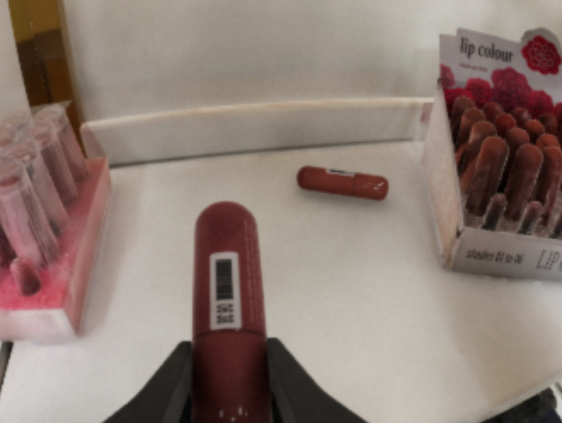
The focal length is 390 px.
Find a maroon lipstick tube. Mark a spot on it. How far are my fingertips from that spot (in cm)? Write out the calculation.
Where the fingertips would meet: at (229, 355), depth ≈ 10.5 cm
Maroon lipstick tube: at (220, 328), depth ≈ 9.9 cm
Forward = object depth - fingertip depth = 9.9 - 10.5 = -0.6 cm
Right of the fingertips ≈ -0.3 cm
Down from the fingertips ≈ -1.0 cm
Total distance = √(forward² + right² + down²) = √((-0.6)² + (-0.3)² + (-1.0)²) = 1.2 cm
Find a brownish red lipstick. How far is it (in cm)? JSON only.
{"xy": [496, 152], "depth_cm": 22.7}
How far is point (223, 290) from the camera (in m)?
0.106
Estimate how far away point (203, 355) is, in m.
0.096
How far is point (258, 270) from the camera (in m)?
0.116
